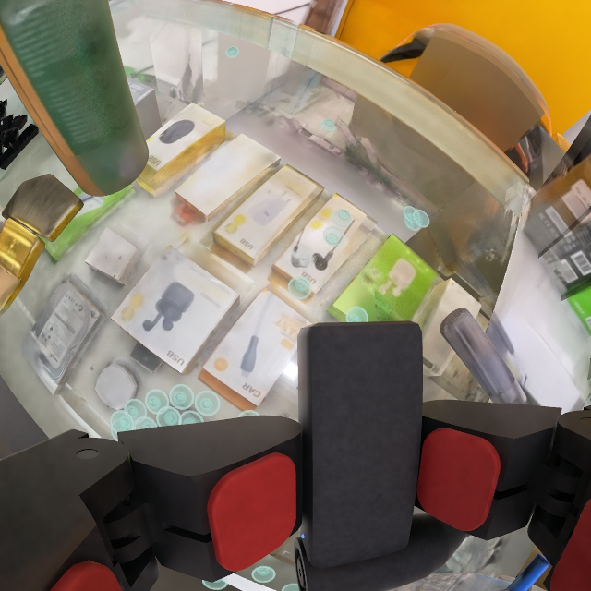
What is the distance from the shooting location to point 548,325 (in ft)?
0.673

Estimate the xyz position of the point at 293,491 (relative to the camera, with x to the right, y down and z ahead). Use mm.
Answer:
(-1, 57, 71)

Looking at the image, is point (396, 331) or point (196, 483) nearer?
point (196, 483)

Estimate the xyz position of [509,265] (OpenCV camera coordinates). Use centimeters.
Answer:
(19.1, -2.7, 21.1)

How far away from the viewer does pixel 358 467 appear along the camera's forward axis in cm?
7.7

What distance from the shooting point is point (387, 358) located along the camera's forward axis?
0.084 metres

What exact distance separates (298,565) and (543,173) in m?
0.563

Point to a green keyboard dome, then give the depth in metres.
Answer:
[119,420], 0.122 metres

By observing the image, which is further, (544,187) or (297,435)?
(544,187)

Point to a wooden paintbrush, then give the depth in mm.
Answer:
(18,254), 130 mm

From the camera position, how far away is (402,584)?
67mm

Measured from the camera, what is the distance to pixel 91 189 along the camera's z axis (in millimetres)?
152

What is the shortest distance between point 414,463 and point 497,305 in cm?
17.5

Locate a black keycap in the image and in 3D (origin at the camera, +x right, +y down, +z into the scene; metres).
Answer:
(14,152), at (-0.246, -0.125, 0.147)

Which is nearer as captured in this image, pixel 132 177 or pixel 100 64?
pixel 100 64

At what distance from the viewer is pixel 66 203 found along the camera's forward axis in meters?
0.147

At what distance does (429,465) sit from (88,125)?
21.0cm

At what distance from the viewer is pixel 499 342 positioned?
0.187m

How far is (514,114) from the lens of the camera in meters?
0.613

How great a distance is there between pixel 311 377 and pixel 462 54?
1.031 m

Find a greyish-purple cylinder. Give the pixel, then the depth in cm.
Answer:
(486, 361), 15.6 cm
